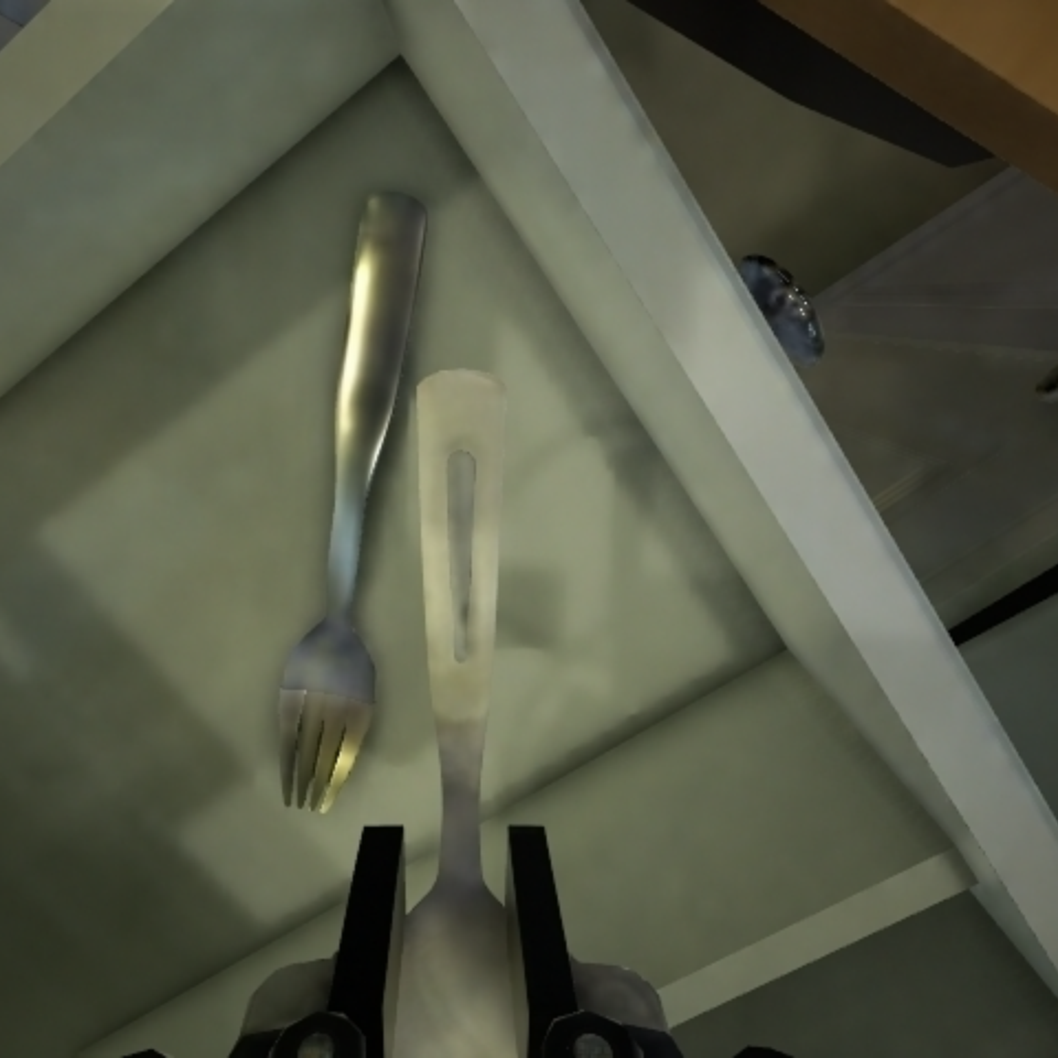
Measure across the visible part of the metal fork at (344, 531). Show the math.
True size ≈ 20.2 cm
Edge pixels: (314, 810), (382, 191)
Size in pixels = √((382 - 314)² + (810 - 191)²) = 623 px
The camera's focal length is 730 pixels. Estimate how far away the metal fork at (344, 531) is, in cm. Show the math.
Distance from the camera = focal length · true size / size in pixels = 730 · 20.2 / 623 = 23.7 cm
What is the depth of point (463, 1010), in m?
0.14
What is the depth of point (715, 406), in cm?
10.8
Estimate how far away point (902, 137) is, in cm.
20.4
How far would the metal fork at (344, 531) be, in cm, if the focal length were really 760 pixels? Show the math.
Distance from the camera = focal length · true size / size in pixels = 760 · 20.2 / 623 = 24.6 cm
